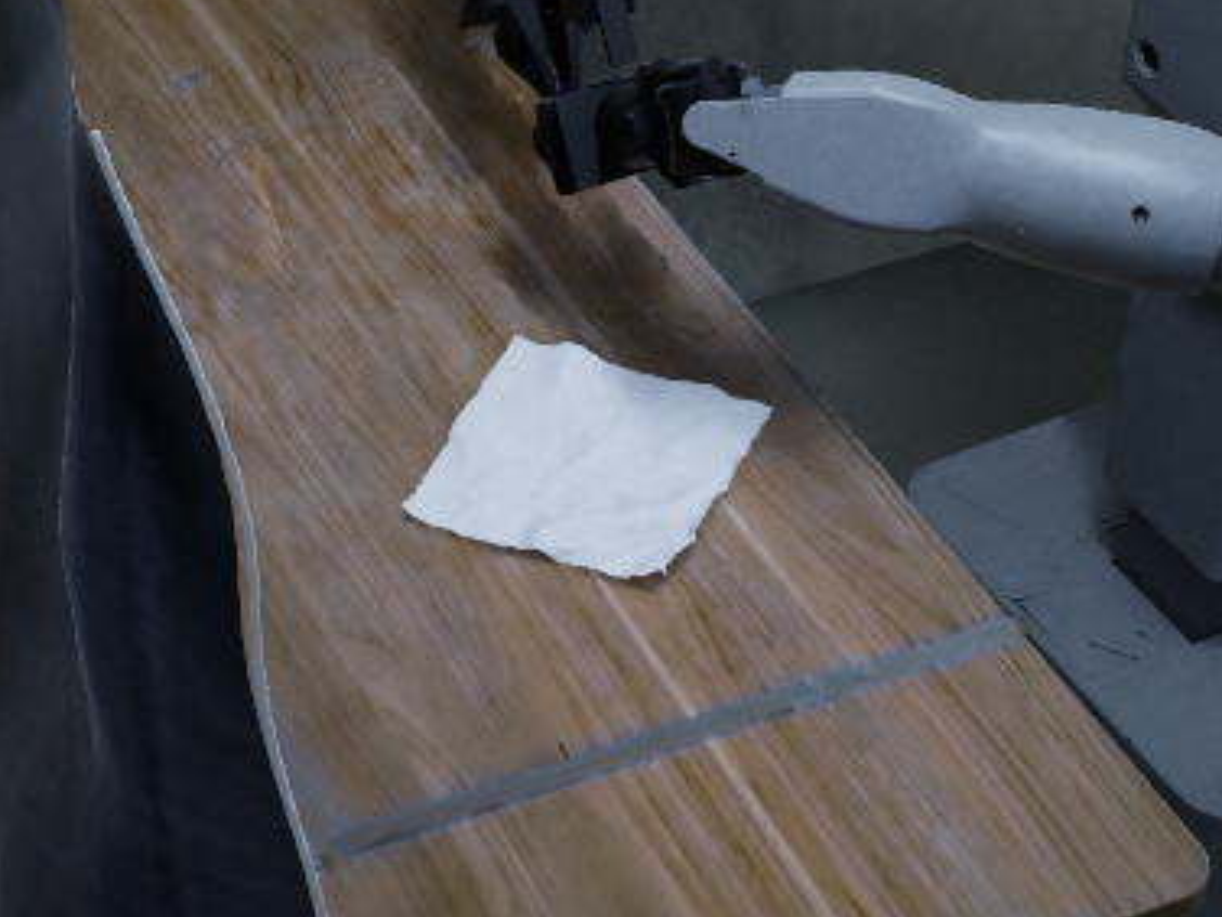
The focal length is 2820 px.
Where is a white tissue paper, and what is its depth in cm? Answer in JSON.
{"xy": [550, 437], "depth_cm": 190.7}
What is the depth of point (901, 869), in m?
1.62
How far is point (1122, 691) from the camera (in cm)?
255.7
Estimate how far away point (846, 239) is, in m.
3.35
